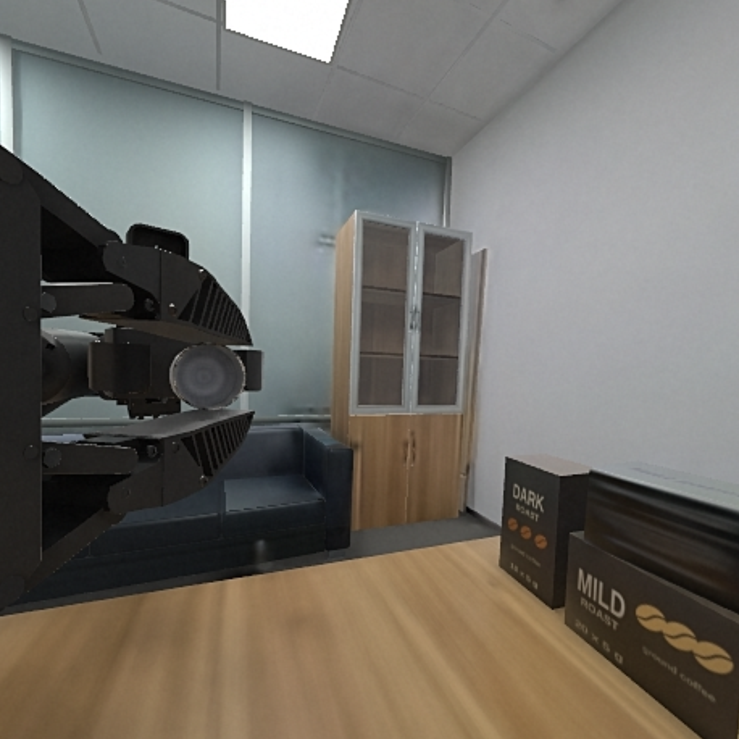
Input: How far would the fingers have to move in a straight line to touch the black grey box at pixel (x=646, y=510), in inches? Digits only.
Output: 13.7
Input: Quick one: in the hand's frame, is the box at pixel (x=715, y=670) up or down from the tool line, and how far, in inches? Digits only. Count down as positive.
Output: 8.2
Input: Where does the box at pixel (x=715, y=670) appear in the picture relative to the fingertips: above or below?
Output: below
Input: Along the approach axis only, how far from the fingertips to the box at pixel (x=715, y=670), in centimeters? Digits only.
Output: 12.0
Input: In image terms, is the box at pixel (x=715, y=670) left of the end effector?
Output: no
